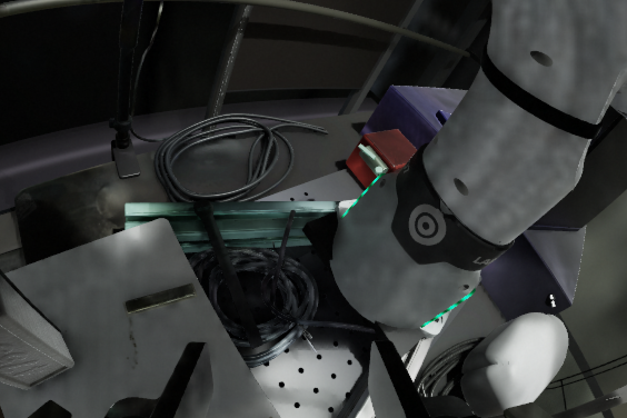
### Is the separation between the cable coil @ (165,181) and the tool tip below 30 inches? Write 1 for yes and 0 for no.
1

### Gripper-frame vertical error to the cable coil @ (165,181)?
up 1.5 inches

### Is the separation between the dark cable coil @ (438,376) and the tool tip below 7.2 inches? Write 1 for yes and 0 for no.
0

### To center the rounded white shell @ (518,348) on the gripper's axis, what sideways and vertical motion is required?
right 10.6 inches; down 5.6 inches

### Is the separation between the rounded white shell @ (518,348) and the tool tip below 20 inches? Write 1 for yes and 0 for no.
1

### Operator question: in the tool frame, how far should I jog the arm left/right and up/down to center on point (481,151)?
right 4.9 inches; up 2.9 inches

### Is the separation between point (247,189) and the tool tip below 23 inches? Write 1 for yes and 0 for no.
1

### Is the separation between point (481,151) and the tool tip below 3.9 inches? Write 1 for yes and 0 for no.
0

